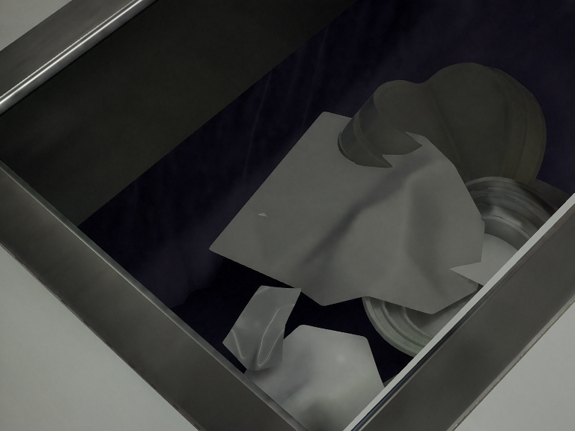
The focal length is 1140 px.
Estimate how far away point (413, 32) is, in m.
0.691
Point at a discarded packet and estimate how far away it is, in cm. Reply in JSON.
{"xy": [258, 325], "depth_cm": 51.8}
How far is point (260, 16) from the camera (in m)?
0.428
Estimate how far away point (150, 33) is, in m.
0.385
